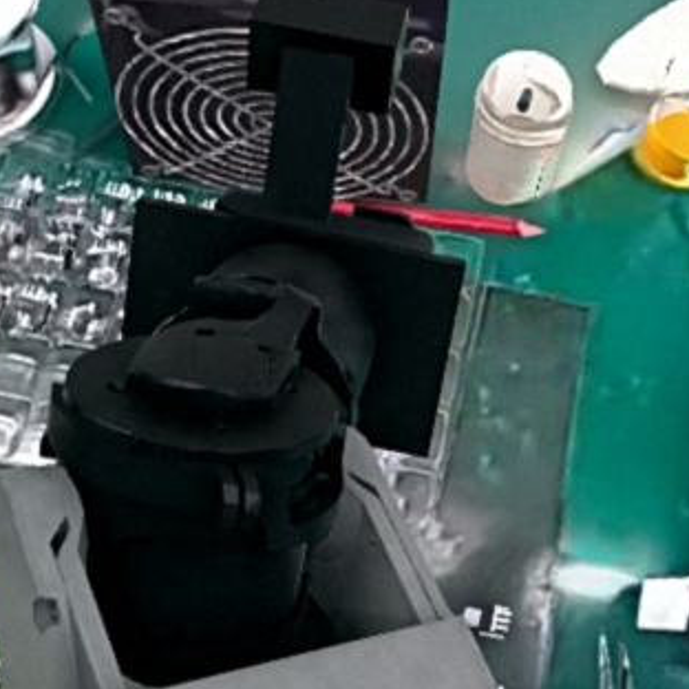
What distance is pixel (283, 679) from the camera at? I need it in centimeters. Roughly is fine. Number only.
30

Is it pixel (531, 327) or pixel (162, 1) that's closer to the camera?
pixel (162, 1)

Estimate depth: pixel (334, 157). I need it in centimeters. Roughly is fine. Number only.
41

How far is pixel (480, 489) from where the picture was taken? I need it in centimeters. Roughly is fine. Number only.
54

